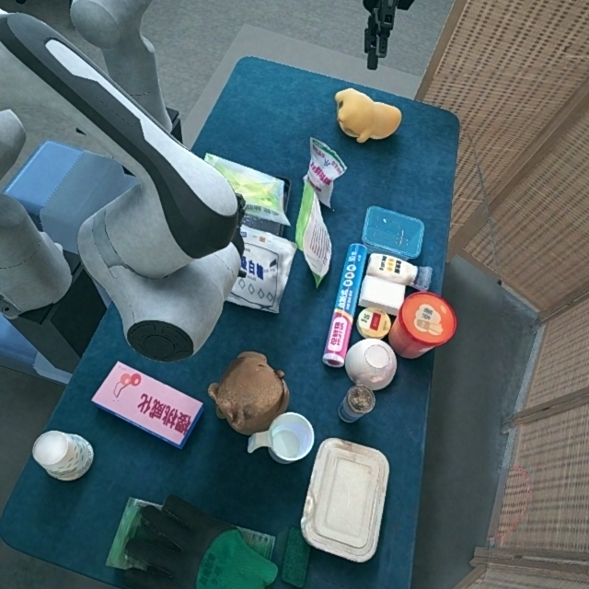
Input: What's the depth of the yellow toy located at 383,123 in this frame?
Output: Roughly 1.23 meters from the viewpoint.
Input: Which is further off, the spot at pixel 290,94 or the spot at pixel 372,52?
Output: The spot at pixel 290,94 lies farther out.
Input: depth of the orange tub located at 405,347
Output: About 0.94 meters.
Input: Which one is farther, camera-wise: the spot at pixel 151,109 or the spot at pixel 494,108?
Output: The spot at pixel 494,108, by depth.
Input: I'd like to know which is nearer the camera: the spot at pixel 569,83 or the spot at pixel 524,202.
Output: The spot at pixel 569,83 is closer to the camera.
Input: Let me know the depth of the spot at pixel 575,543.
Output: Somewhere near 1.16 meters.
Input: how far apart the yellow toy located at 383,123 and the orange tub located at 405,347
Output: My estimate is 0.64 meters.
